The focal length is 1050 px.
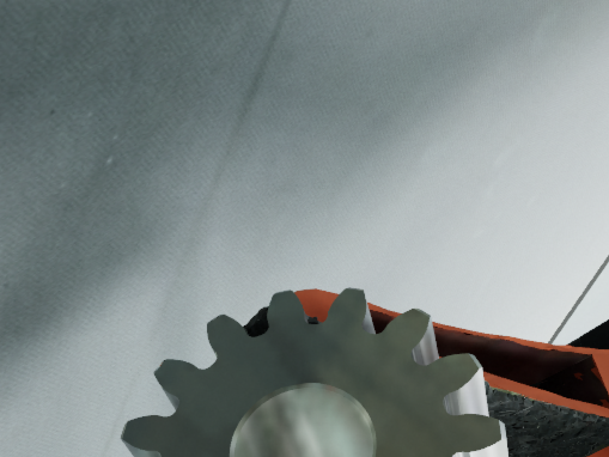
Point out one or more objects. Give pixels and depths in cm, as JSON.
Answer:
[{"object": "gray gear", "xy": [437, 439], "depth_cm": 10.9}]

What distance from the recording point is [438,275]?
1.577 ft

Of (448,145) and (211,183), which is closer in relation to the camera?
(211,183)

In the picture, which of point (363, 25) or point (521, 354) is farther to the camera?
point (363, 25)

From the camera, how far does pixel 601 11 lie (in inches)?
16.58

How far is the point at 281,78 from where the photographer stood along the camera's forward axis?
0.855 feet

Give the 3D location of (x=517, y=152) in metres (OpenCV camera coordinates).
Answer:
(0.091, -0.032, 0.454)

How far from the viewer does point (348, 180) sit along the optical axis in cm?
33.3

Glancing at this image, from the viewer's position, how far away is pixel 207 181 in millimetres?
264

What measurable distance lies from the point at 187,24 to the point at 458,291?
1.096ft

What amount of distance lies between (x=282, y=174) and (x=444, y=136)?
9.9 cm

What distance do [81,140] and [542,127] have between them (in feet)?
0.946

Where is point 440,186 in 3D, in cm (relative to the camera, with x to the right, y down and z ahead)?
(5.2, -1.6, 40.5)

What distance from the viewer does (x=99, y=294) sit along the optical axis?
258 mm

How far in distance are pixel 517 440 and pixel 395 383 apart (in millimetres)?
51

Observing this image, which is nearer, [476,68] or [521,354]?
[521,354]

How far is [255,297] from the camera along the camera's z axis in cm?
33.4

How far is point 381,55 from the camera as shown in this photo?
295 millimetres
